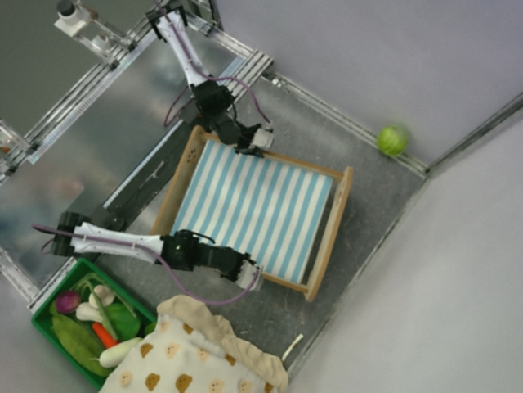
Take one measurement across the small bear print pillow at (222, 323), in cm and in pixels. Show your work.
Real span ~ 8.3 cm
Edges: (212, 315), (233, 332)
Span in the image = sqrt((233 - 212)**2 + (332 - 315)**2) = 27 px
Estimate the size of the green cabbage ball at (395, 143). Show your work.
Real span ~ 10.1 cm
Edges: (381, 129), (403, 151)
Span in the image = sqrt((403 - 381)**2 + (151 - 129)**2) = 31 px
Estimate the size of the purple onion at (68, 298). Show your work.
Real span ~ 6.8 cm
Edges: (68, 290), (68, 313)
Span in the image = 313 - 290 = 23 px
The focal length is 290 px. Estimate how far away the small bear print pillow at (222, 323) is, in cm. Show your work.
Distance = focal length * real span / span in the image = 290 * 8.3 / 27 = 89.1 cm
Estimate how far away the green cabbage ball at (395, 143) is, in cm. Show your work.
Distance = focal length * real span / span in the image = 290 * 10.1 / 31 = 94.5 cm
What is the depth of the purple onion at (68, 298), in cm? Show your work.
Distance = focal length * real span / span in the image = 290 * 6.8 / 23 = 85.7 cm
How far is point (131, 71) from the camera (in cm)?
119.9
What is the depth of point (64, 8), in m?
1.193
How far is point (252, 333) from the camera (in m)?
0.911
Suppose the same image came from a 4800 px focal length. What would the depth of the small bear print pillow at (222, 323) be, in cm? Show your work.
Distance = focal length * real span / span in the image = 4800 * 8.3 / 27 = 1475.6 cm
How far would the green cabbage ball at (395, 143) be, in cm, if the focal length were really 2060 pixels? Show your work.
Distance = focal length * real span / span in the image = 2060 * 10.1 / 31 = 671.2 cm
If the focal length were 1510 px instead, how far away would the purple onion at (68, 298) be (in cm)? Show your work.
Distance = focal length * real span / span in the image = 1510 * 6.8 / 23 = 446.4 cm
